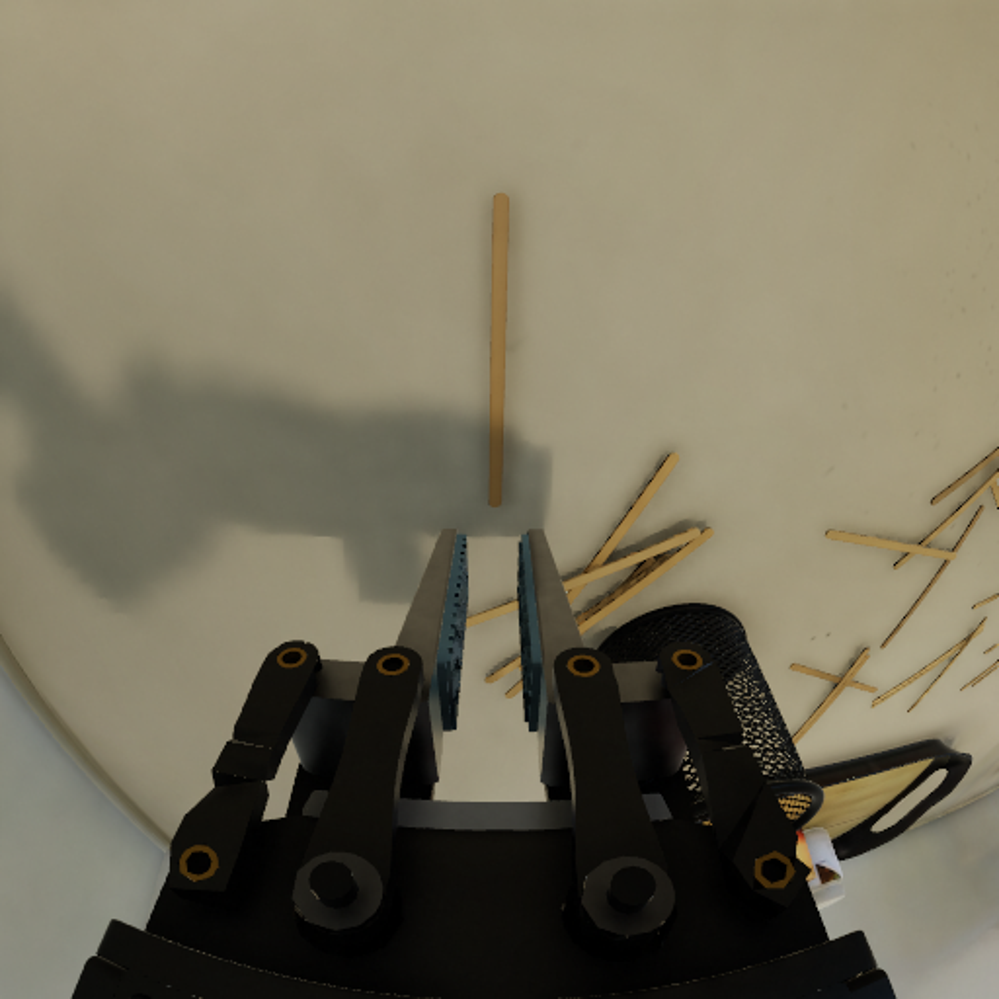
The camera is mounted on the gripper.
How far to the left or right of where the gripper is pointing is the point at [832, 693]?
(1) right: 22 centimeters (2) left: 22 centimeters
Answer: (1) right: 22 centimeters
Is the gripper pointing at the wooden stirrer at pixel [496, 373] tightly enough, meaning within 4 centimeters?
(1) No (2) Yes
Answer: (1) No
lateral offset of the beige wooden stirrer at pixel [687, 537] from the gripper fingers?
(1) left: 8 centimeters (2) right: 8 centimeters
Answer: (2) right: 8 centimeters
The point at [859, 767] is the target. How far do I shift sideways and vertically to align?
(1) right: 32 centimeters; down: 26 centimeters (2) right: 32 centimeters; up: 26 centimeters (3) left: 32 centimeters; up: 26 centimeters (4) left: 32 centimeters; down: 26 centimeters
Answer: (1) right: 32 centimeters; down: 26 centimeters
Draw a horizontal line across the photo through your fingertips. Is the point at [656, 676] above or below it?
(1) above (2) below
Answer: (2) below
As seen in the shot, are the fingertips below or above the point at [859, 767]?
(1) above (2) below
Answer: (1) above
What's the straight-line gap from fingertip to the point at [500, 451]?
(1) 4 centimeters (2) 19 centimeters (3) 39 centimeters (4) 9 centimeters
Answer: (1) 4 centimeters
